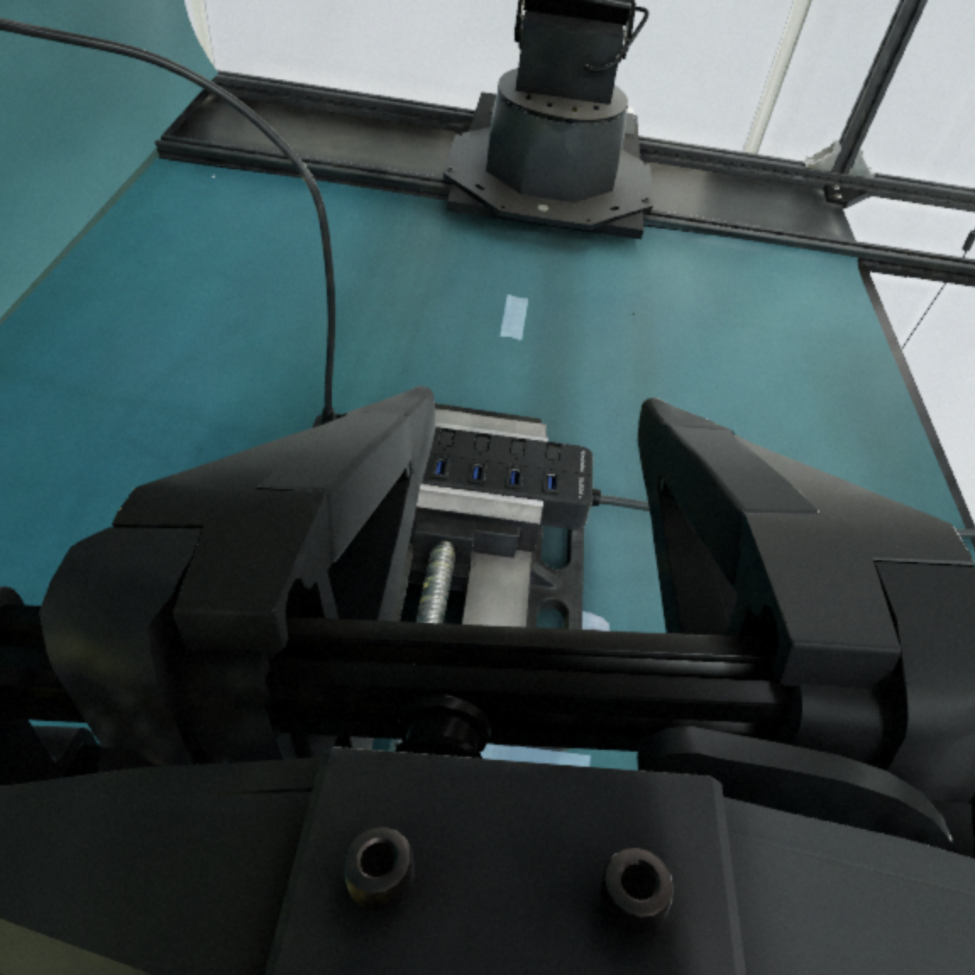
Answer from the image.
### Which way, and how far, should the hand shift sideways to be centered on the black usb hub at pixel 456,457 in centimeters? Just the number. Count right as positive.
-4.9

### Measure the gap from the fingertips to the dark grey usb cable at pixel 33,31. (in centimeters) Just the number.
23.1

### to reach the spot at 562,358 do the jaws go right? Write 1 for yes and 0 for no.
1

### how far to the spot at 158,403 from the fingertips
(in centimeters) Just the number.
42.8

### How far should the hand move laterally to line up with the spot at 347,349 in centimeters? Just the number. Use signs: + is right.
-15.2

### Approach-axis distance from fingertips to the black usb hub at pixel 456,457, please. (in centimeters) Just the number.
20.4

### How far must the jaws travel forward to reach the level of the spot at 562,358 in centimeters? Just the number.
39.2

### Would the gripper still be short of the spot at 347,349 after advancing 30cm in the direction it points? Write 1 for yes and 0 for no.
1

